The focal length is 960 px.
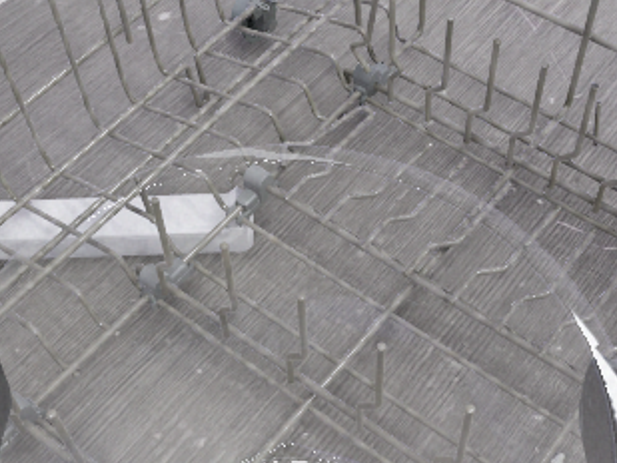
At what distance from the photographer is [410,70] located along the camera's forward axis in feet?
2.17

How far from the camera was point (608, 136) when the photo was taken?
0.62 meters

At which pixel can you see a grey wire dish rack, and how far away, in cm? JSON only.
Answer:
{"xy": [258, 20], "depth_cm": 66.0}

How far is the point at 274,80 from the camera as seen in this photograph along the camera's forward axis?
0.66m

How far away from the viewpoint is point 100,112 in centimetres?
65.2

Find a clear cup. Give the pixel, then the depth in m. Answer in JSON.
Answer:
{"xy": [366, 364], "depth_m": 0.161}

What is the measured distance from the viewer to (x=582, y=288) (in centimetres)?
54.9
